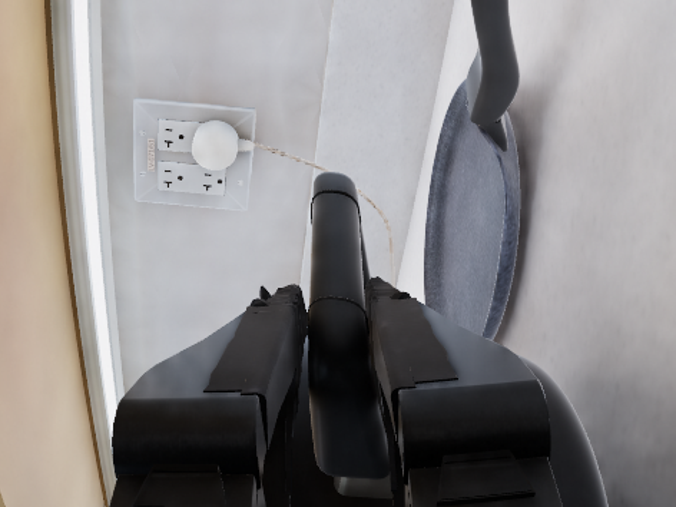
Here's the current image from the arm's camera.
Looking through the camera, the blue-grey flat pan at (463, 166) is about 549 mm away.
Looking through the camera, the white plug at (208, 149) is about 676 mm away.
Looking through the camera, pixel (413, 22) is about 631 mm away.
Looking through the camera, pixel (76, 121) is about 583 mm away.
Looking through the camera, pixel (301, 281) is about 808 mm away.
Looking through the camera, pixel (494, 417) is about 90 mm away.
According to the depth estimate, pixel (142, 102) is 675 mm from the camera.
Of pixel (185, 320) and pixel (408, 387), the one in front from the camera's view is pixel (408, 387).
